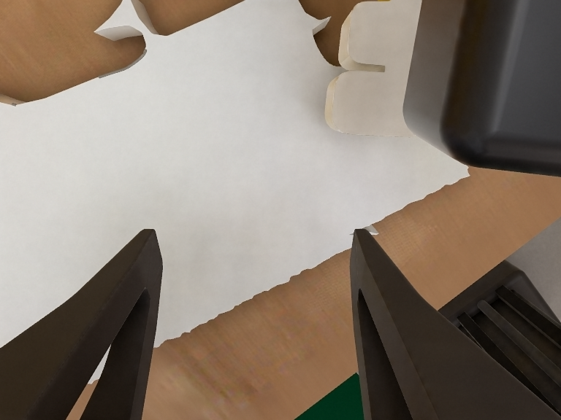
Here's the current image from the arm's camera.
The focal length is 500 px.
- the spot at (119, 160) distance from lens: 21.9 centimeters
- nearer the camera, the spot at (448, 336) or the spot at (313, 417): the spot at (448, 336)
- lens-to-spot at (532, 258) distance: 82.1 centimeters
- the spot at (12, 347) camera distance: 8.0 centimeters
